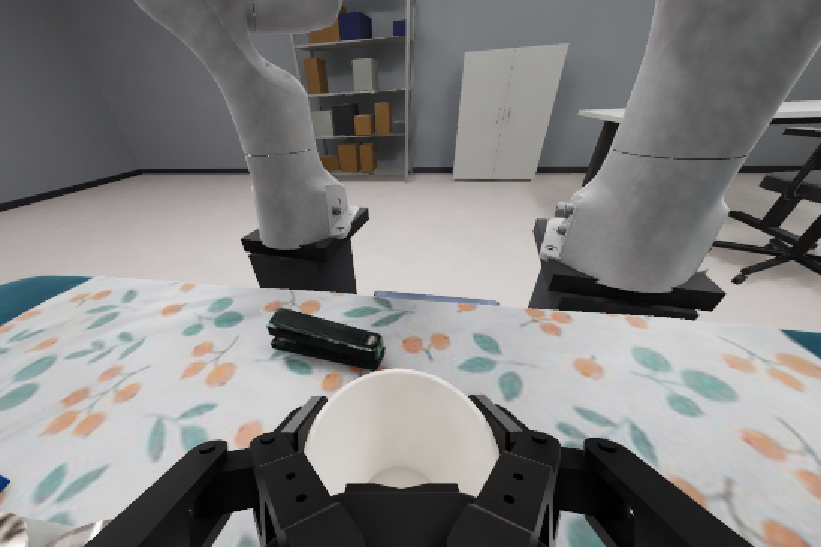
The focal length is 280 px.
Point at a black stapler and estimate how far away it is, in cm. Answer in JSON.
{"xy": [286, 329], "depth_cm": 27.0}
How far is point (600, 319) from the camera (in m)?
0.318
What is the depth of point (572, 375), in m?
0.258
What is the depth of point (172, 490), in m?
0.075
